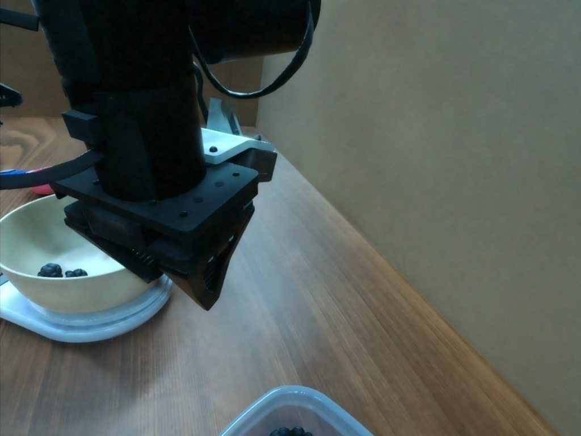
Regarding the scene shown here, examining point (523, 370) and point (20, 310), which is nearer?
point (20, 310)

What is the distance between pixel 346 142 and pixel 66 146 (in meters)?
0.635

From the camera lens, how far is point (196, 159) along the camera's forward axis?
0.170 m

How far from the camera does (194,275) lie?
0.568 feet

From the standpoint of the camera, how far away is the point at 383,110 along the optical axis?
21.51 inches

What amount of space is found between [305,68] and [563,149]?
592mm

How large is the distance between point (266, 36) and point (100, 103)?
0.285 feet

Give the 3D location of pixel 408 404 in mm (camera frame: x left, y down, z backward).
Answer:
(-122, 193, -335)

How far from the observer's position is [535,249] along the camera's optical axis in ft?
1.139

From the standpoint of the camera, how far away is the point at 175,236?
0.150m

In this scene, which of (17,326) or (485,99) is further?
(485,99)

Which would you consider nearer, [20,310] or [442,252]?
[20,310]

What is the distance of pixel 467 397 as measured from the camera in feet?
1.160

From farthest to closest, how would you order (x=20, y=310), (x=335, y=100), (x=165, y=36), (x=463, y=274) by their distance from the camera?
(x=335, y=100)
(x=463, y=274)
(x=20, y=310)
(x=165, y=36)

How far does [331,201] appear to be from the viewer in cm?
71.0

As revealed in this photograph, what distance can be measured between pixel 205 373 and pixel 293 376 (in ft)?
0.297

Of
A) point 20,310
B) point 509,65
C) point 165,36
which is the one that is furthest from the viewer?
point 509,65

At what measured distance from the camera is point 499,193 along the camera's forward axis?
1.242ft

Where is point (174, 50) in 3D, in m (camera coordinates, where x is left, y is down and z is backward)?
(0.048, -0.070, -0.136)

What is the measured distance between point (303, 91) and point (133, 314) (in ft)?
2.108

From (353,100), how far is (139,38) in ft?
1.796

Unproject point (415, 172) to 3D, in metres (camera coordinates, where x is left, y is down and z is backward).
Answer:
(-0.189, -0.069, -0.491)

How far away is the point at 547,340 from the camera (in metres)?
0.342
